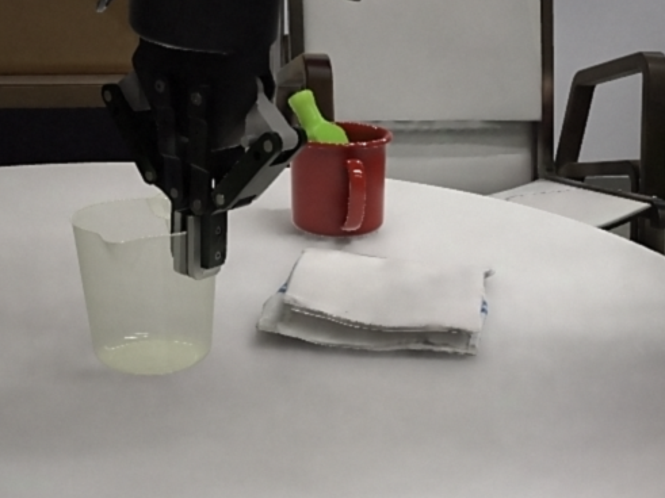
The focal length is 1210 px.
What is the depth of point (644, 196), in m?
1.727
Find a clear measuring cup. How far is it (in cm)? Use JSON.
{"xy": [172, 322], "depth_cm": 66.5}
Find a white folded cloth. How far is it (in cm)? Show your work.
Location: (450, 307)
Edge pixels: (277, 292), (486, 314)
Apparent size = √((486 - 277)² + (314 - 292)²) = 210 px
Actual size ≈ 15.0 cm
Depth = focal length · actual size / apparent size = 1210 · 15.0 / 210 = 86.4 cm
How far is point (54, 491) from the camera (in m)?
0.596
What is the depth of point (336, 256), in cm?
90.4
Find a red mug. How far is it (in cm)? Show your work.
Location: (352, 207)
Edge pixels: (290, 174), (384, 184)
Apparent size = √((384 - 290)² + (184 - 174)²) = 95 px
Actual size ≈ 7.9 cm
Depth = focal length · actual size / apparent size = 1210 · 7.9 / 95 = 100.6 cm
